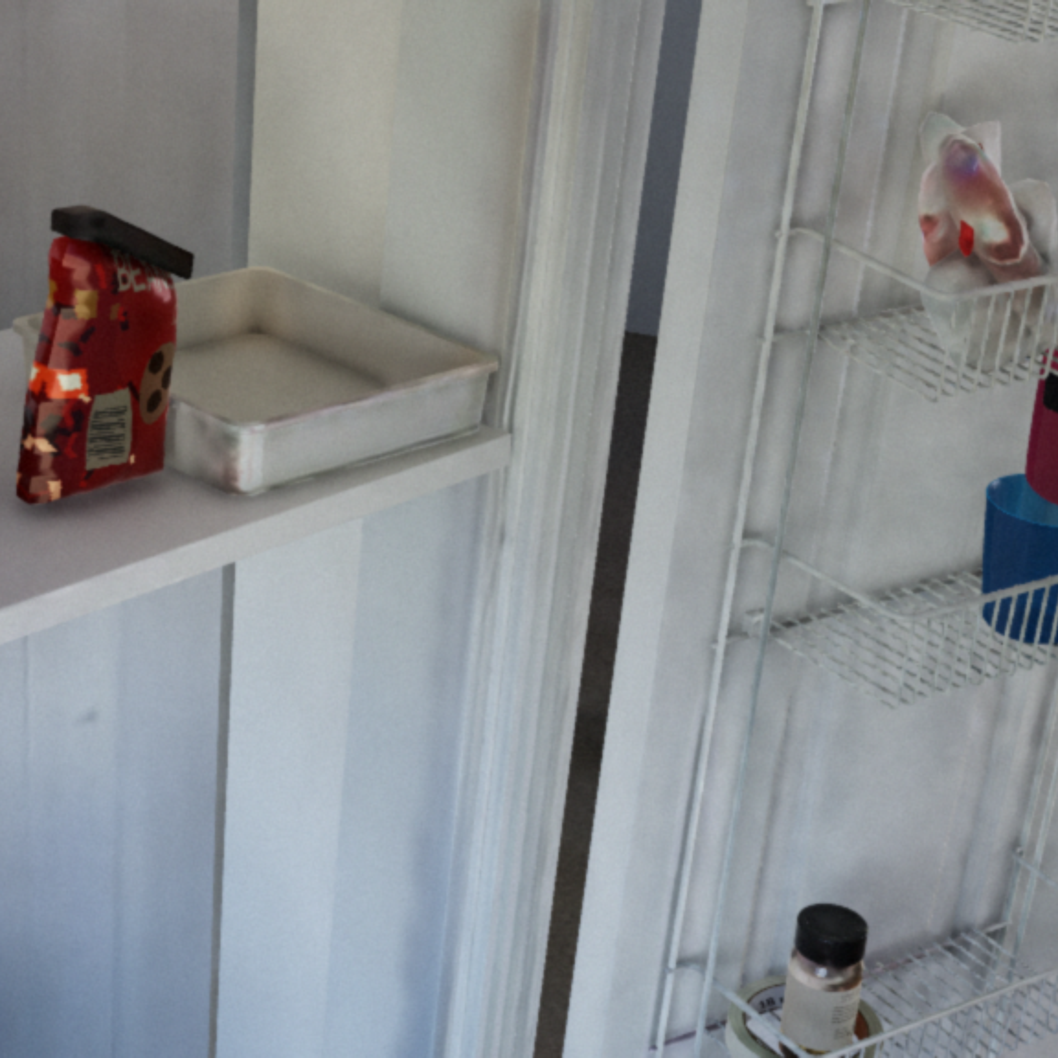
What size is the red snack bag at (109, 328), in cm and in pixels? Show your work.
Real span: about 14.6 cm
Opposite edges: (86, 493), (124, 222)
Span in pixels = sqrt((124 - 86)^2 + (493 - 222)^2) = 274 px
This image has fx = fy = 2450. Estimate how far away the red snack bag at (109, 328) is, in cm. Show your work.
Distance from the camera = focal length * real span / span in pixels = 2450 * 14.6 / 274 = 130.5 cm
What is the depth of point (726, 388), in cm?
138.5
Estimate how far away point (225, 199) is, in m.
1.57
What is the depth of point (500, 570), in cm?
142.5
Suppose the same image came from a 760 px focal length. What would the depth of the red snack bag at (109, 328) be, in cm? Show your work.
Distance from the camera = focal length * real span / span in pixels = 760 * 14.6 / 274 = 40.5 cm
